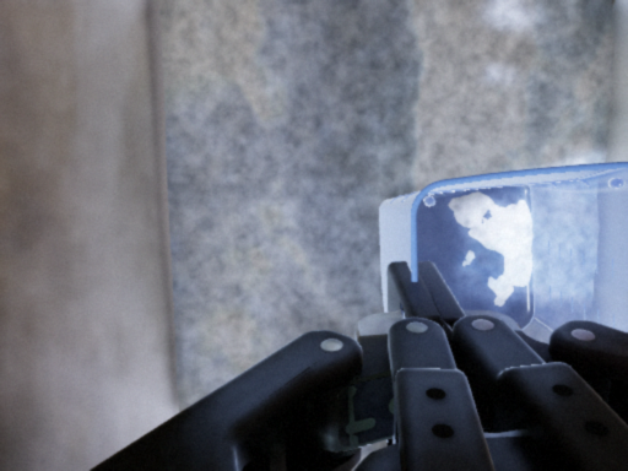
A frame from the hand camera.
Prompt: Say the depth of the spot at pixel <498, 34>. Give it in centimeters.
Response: approximately 21.0 cm

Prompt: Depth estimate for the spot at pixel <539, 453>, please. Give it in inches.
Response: approximately 3.6 in

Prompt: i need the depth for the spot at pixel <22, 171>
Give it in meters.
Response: approximately 0.097 m

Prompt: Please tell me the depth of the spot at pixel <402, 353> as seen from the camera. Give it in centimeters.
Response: approximately 11.3 cm

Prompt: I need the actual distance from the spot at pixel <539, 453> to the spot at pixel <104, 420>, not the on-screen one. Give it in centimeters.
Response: approximately 9.7 cm

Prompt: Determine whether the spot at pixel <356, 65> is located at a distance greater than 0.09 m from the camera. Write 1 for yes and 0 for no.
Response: 1

